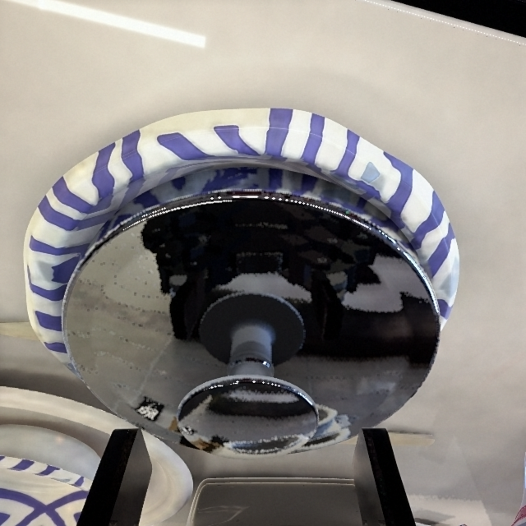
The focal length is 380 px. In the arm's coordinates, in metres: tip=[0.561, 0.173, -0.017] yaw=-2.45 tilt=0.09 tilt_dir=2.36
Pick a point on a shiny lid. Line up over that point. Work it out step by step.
Shiny lid: pixel (335, 302)
Spot straight below the gripper: (251, 361)
Gap right in the picture ≈ 0.026 m
Gap up in the picture ≈ 0.031 m
Picture right, in the arm's axes = (cos(yaw), sin(yaw)) = (cos(-2.45), sin(-2.45)) = (-0.770, -0.638)
Picture up, in the arm's axes = (-sin(yaw), cos(yaw)) = (0.638, -0.770)
Move = gap right * picture right + gap up * picture up = 0.026 * (-0.770, -0.638) + 0.031 * (0.638, -0.770) = (0.000, -0.040) m
New position = tip + move = (0.561, 0.173) + (0.000, -0.040) = (0.561, 0.133) m
Distance to move = sqrt(0.000^2 + (-0.040)^2) = 0.040 m
Lined up already (within 0.02 m)? 0.040 >= 0.02, so no
